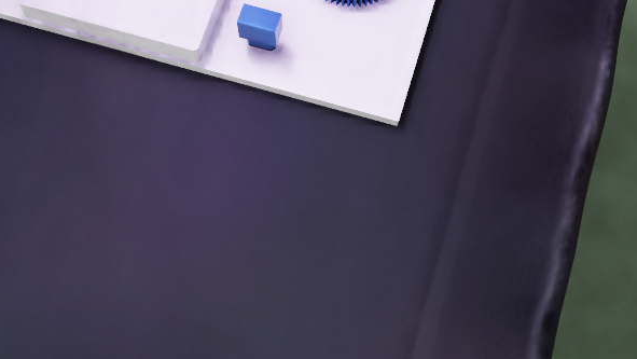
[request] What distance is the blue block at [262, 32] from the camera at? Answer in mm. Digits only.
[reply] 497
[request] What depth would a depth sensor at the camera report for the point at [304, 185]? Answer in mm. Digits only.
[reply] 497
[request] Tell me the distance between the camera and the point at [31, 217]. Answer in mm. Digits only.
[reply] 488
